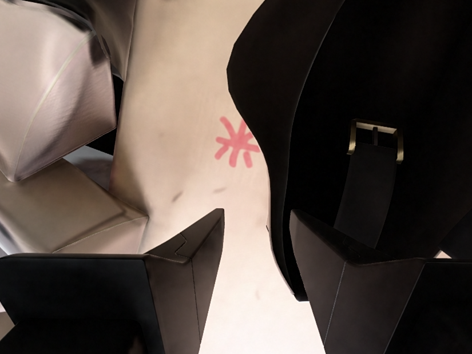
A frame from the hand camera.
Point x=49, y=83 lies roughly 8 inches from the fingertips.
